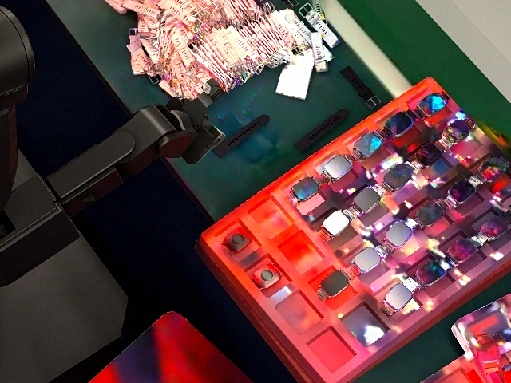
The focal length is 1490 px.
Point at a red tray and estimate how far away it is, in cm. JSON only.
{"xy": [283, 352], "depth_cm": 243.6}
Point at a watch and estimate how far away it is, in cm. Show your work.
Position in the image: (368, 198)
Edge pixels: (352, 214), (380, 185)
Span in pixels = √((380 - 352)² + (214 - 185)²) = 40 px
Real span ≈ 7.1 cm
Depth = focal length · real span / span in pixels = 1490 · 7.1 / 40 = 264.5 cm
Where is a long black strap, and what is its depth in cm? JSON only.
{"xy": [221, 151], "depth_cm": 263.3}
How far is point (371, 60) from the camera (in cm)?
273.3
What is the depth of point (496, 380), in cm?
238.4
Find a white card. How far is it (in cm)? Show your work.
Position in the image: (296, 88)
Edge pixels: (282, 71), (310, 78)
Span in pixels = √((310 - 282)² + (78 - 71)²) = 29 px
Real span ≈ 5.4 cm
Depth = focal length · real span / span in pixels = 1490 · 5.4 / 29 = 277.4 cm
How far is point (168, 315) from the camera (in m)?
2.827
